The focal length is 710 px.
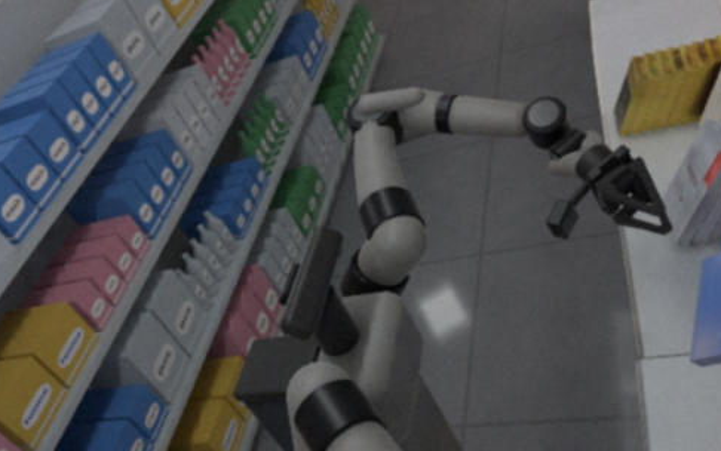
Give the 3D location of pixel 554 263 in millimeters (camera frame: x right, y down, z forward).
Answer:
(726, 144, 2710)

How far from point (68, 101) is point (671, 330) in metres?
1.723

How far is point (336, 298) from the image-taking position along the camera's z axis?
0.933 metres

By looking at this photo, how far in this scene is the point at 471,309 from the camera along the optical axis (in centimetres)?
270.0

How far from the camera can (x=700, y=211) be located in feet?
3.713

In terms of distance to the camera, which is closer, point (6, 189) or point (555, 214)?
point (555, 214)

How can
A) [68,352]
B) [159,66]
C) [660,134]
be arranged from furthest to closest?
1. [159,66]
2. [68,352]
3. [660,134]

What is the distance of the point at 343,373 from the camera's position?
0.837m

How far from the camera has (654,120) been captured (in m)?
1.409

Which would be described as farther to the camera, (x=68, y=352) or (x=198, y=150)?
(x=198, y=150)

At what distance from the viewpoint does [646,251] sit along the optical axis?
120.5 cm

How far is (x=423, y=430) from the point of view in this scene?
1096 millimetres

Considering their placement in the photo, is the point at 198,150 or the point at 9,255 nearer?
the point at 9,255

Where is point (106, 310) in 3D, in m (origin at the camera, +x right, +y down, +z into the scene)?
(-0.745, 0.250, 2.041)

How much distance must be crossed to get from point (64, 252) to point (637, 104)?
1.689 metres

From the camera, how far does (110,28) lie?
7.498 ft

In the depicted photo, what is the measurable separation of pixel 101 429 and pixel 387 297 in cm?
140.1

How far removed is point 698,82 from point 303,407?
984mm

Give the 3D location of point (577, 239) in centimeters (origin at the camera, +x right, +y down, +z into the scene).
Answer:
(82.5, 5.5, 275.4)

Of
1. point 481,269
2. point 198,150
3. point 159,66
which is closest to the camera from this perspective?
point 159,66

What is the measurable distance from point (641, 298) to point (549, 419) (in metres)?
1.202

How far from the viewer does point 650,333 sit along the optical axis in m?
1.083

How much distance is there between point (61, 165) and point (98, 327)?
473mm
